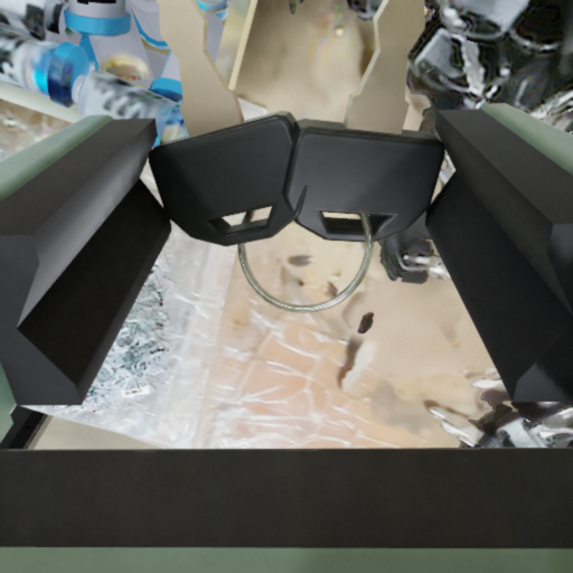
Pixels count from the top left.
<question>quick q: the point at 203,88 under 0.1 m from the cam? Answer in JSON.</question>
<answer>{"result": true}</answer>
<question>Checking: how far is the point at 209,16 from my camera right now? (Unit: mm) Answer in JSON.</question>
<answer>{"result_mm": 154}</answer>
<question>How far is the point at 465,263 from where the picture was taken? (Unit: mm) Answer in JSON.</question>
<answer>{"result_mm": 79}</answer>
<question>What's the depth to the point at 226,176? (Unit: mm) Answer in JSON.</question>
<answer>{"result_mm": 91}</answer>
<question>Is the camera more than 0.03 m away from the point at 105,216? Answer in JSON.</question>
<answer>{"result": true}</answer>
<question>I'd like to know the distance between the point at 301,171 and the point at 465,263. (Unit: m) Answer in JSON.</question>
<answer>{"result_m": 0.030}</answer>
